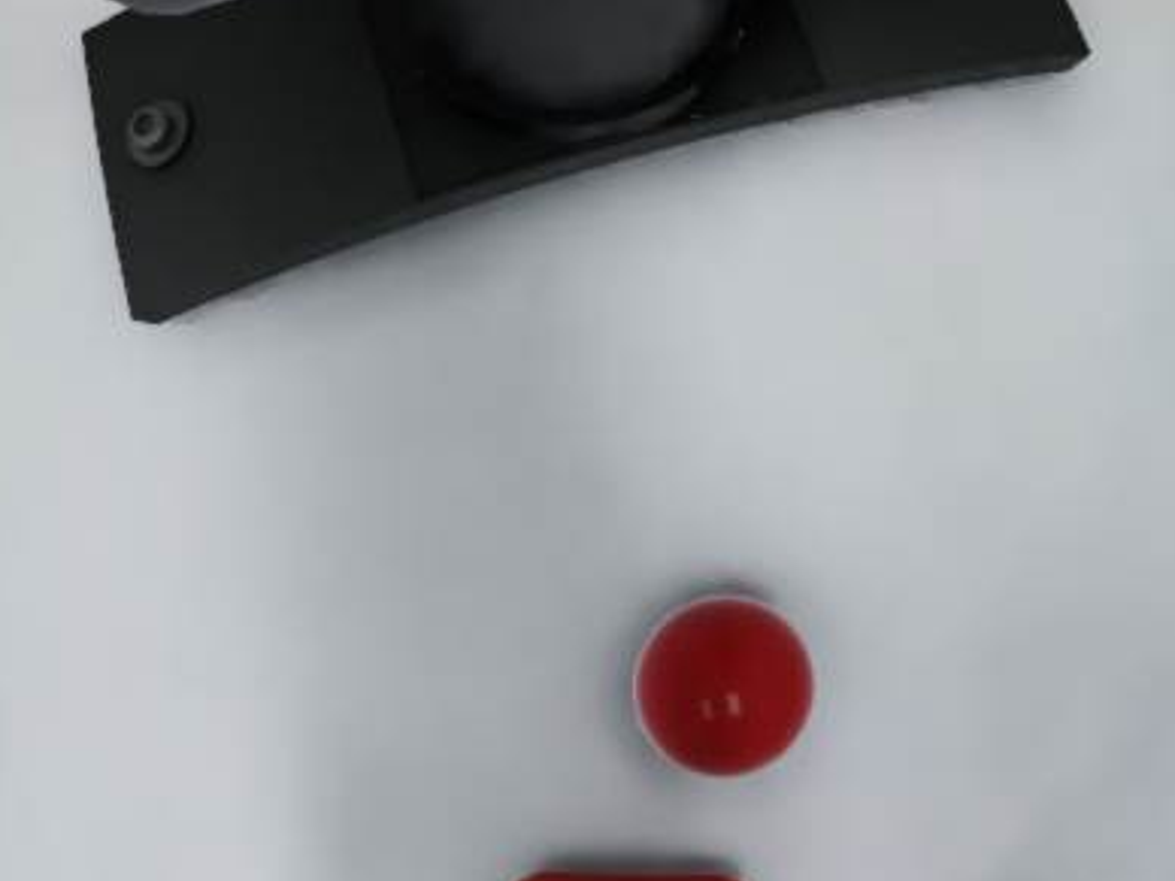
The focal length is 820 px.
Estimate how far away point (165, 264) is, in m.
0.15
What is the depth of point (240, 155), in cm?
14.8
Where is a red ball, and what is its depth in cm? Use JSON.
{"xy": [725, 712], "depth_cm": 12.8}
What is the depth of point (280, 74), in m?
0.14
